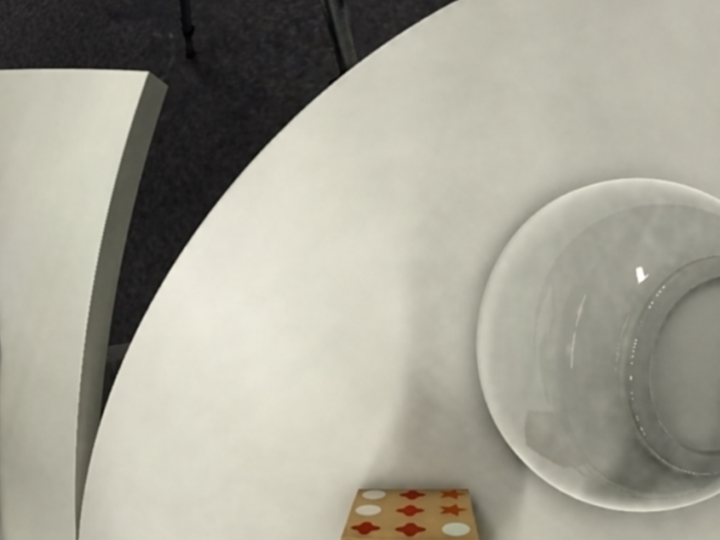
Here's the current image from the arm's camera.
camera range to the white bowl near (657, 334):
0.14 m
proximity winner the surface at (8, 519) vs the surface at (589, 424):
The surface at (589, 424)
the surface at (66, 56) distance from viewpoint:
1.10 m
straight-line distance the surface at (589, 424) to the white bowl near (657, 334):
0.04 m
